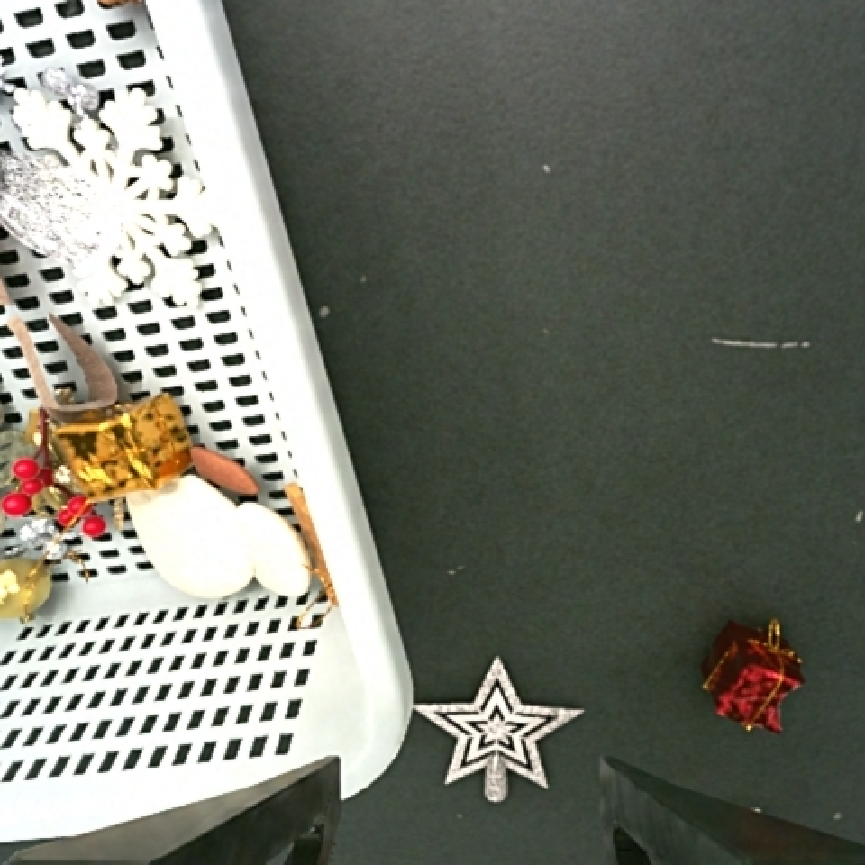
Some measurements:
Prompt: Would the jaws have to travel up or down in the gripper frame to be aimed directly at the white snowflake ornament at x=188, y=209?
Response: up

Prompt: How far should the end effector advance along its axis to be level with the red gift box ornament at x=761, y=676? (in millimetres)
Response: 139 mm

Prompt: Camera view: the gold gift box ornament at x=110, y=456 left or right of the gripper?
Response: left

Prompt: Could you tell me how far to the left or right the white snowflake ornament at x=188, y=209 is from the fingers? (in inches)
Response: left by 4.3 in

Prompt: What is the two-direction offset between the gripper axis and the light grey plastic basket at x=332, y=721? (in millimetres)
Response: left by 56 mm, then down by 33 mm

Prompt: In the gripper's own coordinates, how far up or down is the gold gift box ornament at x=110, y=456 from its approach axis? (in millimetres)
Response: up by 69 mm

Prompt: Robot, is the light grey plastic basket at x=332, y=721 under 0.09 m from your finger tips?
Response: no

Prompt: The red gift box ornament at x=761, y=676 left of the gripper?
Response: no

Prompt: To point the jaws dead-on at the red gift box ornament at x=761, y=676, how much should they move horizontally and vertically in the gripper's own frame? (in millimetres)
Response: right by 130 mm, then down by 35 mm

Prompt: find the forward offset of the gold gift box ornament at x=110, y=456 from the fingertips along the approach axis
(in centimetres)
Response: 10.6 cm

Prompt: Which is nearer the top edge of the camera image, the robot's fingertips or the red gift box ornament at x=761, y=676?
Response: the red gift box ornament at x=761, y=676

